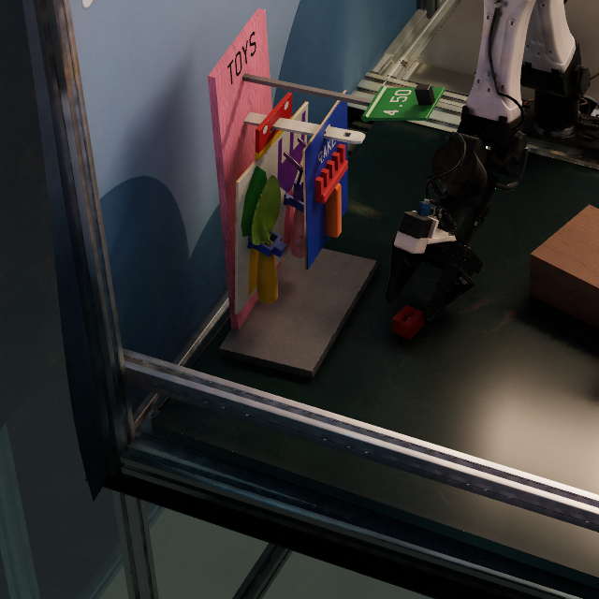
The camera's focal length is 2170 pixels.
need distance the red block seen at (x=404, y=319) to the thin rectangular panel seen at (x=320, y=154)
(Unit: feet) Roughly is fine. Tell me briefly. approx 1 ft
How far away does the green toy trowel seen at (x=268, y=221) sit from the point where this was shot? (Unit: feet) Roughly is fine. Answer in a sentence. It's about 9 ft away.
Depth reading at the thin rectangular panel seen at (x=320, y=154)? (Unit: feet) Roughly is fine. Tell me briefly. Estimated at 9 ft.
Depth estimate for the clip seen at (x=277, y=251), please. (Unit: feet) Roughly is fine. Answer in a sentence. I'd say 9 ft.
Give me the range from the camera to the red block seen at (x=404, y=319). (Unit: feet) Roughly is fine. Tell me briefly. Close to 9 ft.
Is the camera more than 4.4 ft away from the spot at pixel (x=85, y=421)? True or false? True.
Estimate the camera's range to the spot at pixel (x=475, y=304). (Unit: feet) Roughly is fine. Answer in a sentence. The camera is 9 ft from the spot at pixel (x=475, y=304).
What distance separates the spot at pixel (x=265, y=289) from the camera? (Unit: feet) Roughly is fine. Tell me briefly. About 9 ft.
